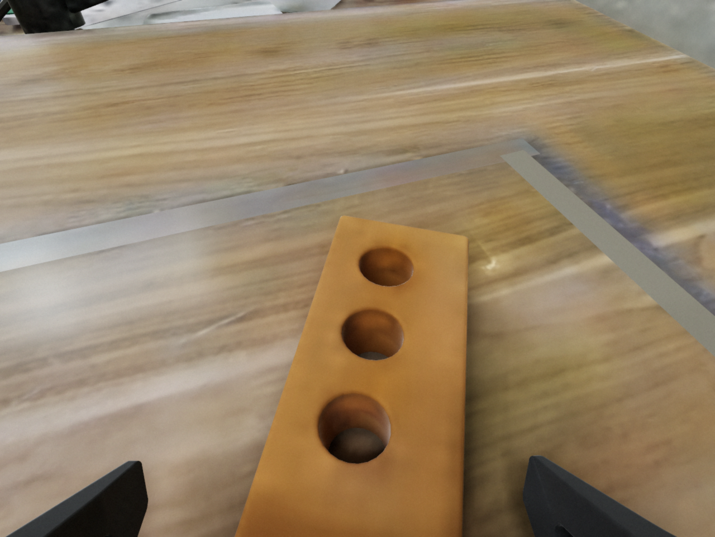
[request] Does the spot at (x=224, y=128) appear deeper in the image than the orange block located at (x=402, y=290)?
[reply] Yep.
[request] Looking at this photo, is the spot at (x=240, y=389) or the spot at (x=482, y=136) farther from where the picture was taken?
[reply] The spot at (x=482, y=136).
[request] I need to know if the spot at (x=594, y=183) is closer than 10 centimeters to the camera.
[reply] Nope.
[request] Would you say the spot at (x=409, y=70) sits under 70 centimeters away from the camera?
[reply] Yep.
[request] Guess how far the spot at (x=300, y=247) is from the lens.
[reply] About 18.5 centimeters.
